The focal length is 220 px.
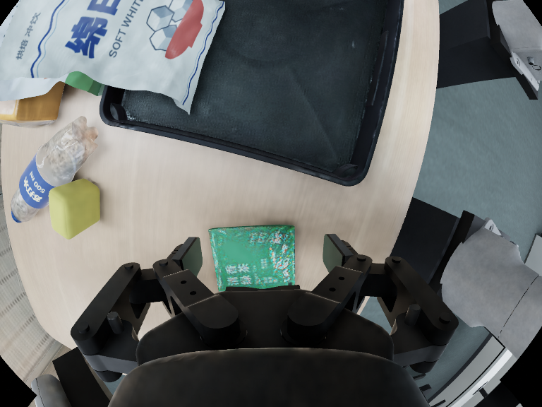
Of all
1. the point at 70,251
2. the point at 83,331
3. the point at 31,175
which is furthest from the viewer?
the point at 70,251

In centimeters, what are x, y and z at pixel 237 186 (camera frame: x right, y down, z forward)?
(-3.5, -1.7, 23.3)

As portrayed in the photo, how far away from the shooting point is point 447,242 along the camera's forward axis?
0.280 metres

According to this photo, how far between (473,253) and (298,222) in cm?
28.0

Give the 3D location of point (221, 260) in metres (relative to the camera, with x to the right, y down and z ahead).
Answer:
(-0.057, 0.066, 0.249)

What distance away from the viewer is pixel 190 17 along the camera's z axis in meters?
0.125

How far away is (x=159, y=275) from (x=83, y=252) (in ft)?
0.901

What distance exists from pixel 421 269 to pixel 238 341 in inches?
15.23

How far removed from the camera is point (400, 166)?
23.8cm

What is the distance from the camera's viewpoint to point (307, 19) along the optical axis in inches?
7.20

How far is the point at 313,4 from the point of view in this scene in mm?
177

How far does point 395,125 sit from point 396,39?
102 millimetres

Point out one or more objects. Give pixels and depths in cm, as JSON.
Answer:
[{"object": "clear bottle", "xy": [67, 149], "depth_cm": 15.4}, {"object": "yellow sponge", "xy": [78, 203], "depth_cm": 17.7}]

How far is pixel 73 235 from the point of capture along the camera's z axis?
0.174 m

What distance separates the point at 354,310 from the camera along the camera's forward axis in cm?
9.0

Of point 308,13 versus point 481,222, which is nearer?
point 308,13

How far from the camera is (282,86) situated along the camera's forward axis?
0.204 m

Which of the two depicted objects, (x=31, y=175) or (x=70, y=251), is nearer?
(x=31, y=175)
